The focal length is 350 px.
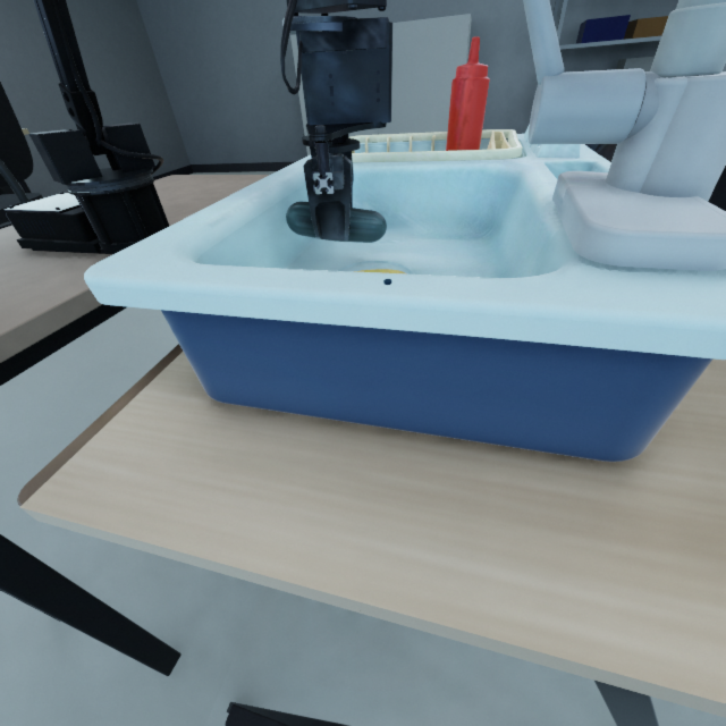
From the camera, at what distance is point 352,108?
0.651 feet

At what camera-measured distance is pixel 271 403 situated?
188mm

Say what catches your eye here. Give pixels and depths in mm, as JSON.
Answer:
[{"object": "yellow dish rack", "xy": [500, 142], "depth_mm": 331}, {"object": "red squeeze bottle", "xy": [467, 103], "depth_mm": 325}]

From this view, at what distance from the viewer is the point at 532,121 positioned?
0.512 feet

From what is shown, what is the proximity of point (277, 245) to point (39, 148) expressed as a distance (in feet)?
1.126

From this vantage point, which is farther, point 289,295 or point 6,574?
point 6,574

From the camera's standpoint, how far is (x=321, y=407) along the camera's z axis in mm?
180

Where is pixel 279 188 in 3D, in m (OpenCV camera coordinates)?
(-0.063, -0.132, 0.266)

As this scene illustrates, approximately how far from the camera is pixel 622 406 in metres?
0.133

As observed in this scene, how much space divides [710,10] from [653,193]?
5.5 centimetres

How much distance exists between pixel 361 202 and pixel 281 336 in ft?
0.720

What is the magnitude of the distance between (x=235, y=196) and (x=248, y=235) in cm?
4.2

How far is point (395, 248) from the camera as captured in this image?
295 millimetres

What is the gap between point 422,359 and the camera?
142 mm

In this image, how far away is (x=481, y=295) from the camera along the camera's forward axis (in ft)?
0.383

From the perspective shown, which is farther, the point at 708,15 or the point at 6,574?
the point at 6,574

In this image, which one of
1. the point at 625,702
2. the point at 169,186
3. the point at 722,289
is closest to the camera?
the point at 722,289

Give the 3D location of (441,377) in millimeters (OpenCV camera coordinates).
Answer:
(33, 6, 146)
